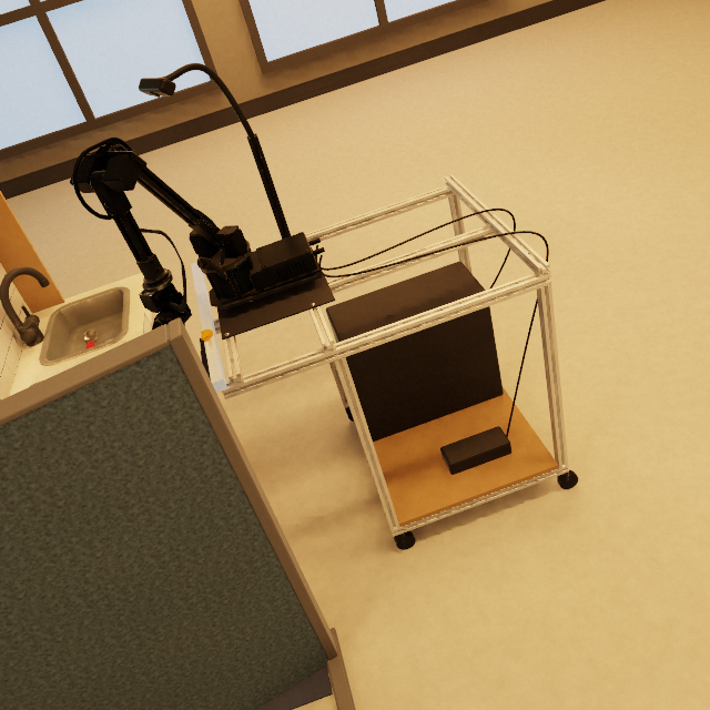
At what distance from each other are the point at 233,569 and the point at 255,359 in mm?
1136

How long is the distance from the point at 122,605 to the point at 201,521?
0.169m

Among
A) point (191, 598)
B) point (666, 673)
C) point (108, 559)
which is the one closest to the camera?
point (108, 559)

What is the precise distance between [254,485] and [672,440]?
977mm

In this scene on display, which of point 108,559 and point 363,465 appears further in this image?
point 363,465

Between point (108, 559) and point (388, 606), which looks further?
point (388, 606)

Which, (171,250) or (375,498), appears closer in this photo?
(375,498)

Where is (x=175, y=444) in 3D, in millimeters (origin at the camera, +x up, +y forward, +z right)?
(-119, 927, -238)

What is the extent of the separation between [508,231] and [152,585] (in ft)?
2.787

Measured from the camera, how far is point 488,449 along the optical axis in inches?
57.53

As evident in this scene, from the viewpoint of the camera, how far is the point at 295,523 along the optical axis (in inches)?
62.88

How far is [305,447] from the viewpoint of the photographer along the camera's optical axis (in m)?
1.790

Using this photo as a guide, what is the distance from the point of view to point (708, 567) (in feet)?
4.168

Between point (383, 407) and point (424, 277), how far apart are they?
1.005 ft

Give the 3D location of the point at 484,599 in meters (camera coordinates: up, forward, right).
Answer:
(-0.467, 1.329, 0.247)

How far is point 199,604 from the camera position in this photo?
1.079 meters

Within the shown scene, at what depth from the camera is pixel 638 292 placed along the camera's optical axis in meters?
1.959

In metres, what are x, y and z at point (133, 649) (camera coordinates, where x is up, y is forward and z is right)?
(-0.449, 1.062, -0.337)

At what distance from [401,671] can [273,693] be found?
23.5 cm

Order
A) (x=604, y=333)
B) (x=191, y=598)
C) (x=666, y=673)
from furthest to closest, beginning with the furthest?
(x=604, y=333), (x=666, y=673), (x=191, y=598)

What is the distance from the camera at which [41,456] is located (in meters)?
0.850

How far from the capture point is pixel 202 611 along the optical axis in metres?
1.090

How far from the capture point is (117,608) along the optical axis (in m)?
1.011
